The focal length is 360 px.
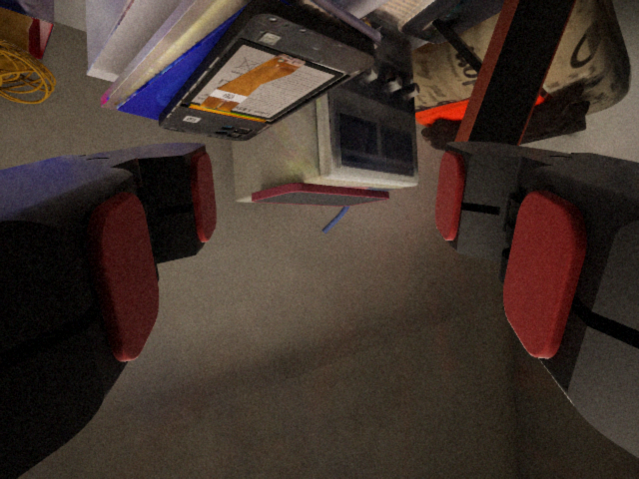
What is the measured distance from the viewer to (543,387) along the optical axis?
108.6 cm

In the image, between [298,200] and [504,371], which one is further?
[504,371]

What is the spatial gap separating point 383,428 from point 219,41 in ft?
2.235

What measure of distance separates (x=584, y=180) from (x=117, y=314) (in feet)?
0.320

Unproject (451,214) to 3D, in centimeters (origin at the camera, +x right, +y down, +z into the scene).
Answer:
(5.1, -1.0, 13.7)

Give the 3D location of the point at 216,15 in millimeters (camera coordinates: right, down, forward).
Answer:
(-47, -102, 163)

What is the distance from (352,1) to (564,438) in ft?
4.315

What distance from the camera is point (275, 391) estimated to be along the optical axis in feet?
1.638

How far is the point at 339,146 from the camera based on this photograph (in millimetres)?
301

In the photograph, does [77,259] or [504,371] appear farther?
[504,371]

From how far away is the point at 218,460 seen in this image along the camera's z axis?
0.436m

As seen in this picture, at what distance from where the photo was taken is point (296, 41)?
0.169 metres

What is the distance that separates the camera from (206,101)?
0.229 metres

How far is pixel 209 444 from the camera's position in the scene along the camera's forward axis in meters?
0.429

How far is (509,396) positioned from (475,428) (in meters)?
0.250

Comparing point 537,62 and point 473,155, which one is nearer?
point 473,155

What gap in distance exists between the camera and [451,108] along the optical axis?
0.587 meters
